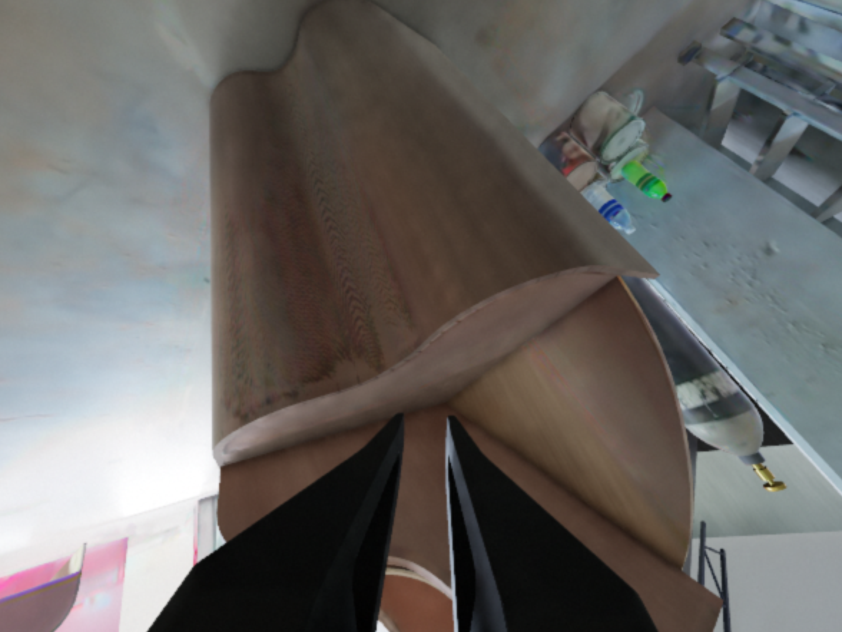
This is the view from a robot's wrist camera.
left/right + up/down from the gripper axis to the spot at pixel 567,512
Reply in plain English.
To line the gripper up with the spot at pixel 567,512 in its own frame, it should move 16.8 centimeters to the right and 25.6 centimeters down.
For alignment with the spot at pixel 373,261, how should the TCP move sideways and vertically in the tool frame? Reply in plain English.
7.6 centimeters to the left and 3.2 centimeters up.
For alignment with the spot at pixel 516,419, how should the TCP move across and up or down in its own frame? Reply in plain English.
Move 13.3 centimeters to the right and 21.7 centimeters down.
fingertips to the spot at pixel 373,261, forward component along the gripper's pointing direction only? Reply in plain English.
The spot at pixel 373,261 is 25.2 centimeters ahead.
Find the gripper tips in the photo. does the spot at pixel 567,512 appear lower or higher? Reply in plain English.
The spot at pixel 567,512 is lower in the photo.
